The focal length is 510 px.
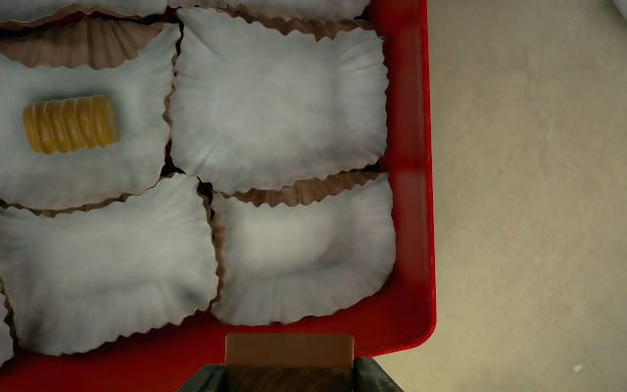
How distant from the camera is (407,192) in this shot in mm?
206

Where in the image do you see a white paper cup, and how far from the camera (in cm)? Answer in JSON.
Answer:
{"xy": [272, 272], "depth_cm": 24.3}

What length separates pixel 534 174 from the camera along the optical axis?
0.26m

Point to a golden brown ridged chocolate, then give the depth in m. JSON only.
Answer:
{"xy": [72, 128], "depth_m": 0.191}

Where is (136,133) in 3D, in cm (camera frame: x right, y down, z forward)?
(-7.4, -2.6, 21.2)

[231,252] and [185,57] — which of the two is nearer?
[185,57]

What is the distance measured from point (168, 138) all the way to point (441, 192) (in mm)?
133

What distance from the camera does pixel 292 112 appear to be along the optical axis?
223 mm

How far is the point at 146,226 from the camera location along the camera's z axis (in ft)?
0.74

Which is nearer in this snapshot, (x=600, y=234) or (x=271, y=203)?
(x=271, y=203)

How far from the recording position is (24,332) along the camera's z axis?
21.7cm

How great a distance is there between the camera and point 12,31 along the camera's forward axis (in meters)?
0.19

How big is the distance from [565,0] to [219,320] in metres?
0.21

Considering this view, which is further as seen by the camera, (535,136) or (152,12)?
(535,136)

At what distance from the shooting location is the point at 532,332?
0.29m

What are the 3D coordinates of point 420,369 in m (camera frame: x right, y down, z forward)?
(0.059, 0.096, 0.281)

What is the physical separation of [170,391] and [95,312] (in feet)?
0.20

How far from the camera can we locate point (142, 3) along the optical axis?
0.640 ft

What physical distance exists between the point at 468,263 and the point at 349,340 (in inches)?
5.73
